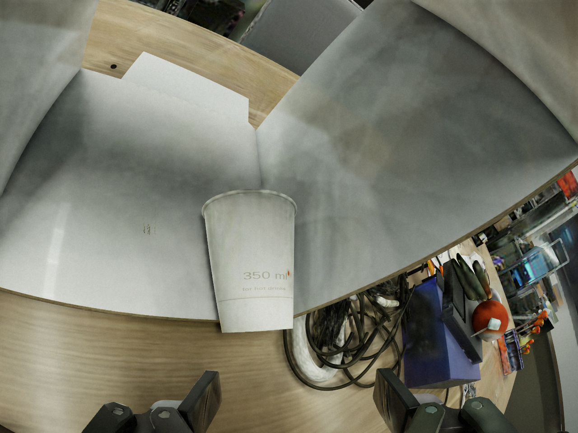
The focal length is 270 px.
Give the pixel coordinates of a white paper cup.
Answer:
(249, 297)

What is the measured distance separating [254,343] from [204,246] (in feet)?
0.360

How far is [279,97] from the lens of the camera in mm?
572

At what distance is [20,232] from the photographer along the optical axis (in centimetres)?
13.8

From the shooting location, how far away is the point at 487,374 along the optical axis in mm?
588

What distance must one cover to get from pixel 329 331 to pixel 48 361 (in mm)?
279

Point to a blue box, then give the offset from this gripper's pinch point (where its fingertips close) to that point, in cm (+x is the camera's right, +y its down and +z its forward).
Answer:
(427,343), offset (21.6, 11.5, 22.3)

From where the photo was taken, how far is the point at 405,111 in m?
0.190

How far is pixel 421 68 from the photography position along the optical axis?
0.181 metres

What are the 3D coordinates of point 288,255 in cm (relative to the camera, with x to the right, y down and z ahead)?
(-0.1, 3.2, 21.2)

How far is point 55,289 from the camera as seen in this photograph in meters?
0.142

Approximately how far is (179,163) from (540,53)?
0.324m

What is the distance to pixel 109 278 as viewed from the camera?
17.7 cm

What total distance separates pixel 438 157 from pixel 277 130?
23.6cm

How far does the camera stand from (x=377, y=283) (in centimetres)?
19.1

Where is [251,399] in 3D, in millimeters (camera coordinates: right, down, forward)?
(-35, 173, 210)

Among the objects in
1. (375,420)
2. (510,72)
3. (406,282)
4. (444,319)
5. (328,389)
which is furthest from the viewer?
(406,282)

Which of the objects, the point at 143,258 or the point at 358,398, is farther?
the point at 358,398

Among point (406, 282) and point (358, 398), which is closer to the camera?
point (358, 398)
